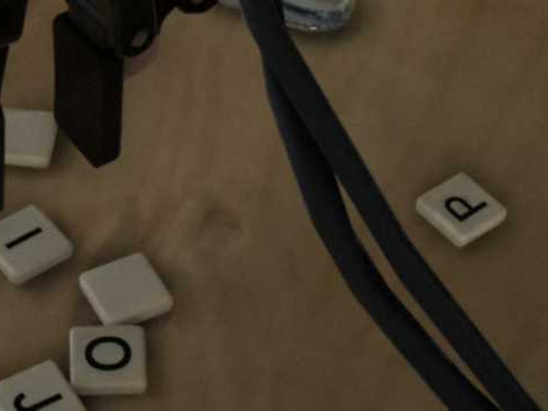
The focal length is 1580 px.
### How far back from the lens is the surface at (392, 405)?
Options: 40.0 centimetres | 21.6 centimetres
40.0 centimetres

### Guess how far the surface at (532, 161) is from the lens.
Options: 31.6 centimetres | 67.8 centimetres | 99.3 centimetres | 46.3 centimetres
46.3 centimetres

### Estimate the camera's range to the surface at (262, 3).
Options: 61.1 centimetres | 34.1 centimetres | 19.0 centimetres | 109.6 centimetres
19.0 centimetres

